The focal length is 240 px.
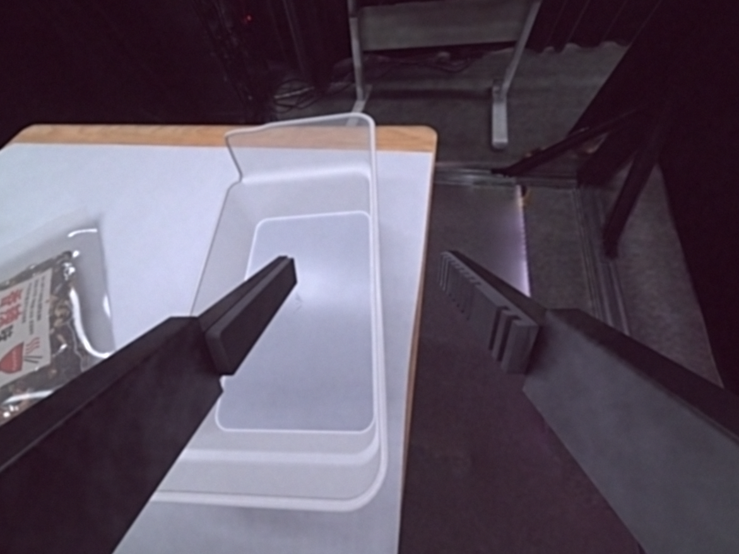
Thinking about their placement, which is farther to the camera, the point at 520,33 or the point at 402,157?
the point at 520,33

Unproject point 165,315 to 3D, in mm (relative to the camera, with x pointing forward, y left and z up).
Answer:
(223, 204, -40)

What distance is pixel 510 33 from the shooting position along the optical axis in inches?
45.60

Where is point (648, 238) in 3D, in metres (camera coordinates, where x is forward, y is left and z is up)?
(0.945, -1.022, 0.134)

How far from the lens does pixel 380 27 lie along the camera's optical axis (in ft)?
3.911

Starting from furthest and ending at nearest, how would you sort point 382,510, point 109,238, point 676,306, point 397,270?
point 676,306 → point 109,238 → point 397,270 → point 382,510

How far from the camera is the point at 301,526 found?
0.148 meters

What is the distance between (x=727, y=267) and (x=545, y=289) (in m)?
0.488

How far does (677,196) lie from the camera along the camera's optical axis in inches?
38.98

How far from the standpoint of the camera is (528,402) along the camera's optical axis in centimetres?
72.7

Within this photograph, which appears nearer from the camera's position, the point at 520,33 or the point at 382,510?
the point at 382,510

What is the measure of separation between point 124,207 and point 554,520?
1.104 metres

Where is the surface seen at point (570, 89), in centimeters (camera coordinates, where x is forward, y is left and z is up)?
(137.0, -105.6, 98.4)

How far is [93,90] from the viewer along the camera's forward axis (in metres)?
1.144

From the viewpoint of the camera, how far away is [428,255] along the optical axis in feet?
3.210

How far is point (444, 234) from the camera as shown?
101.8 centimetres

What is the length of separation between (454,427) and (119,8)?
208.6 cm

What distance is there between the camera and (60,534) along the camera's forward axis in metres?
0.022

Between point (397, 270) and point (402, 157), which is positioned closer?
point (397, 270)

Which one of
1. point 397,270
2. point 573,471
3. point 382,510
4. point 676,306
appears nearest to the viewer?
point 382,510

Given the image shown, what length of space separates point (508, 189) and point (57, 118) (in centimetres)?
211.0

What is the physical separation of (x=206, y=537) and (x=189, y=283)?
0.206 m

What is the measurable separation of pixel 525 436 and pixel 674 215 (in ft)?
3.353
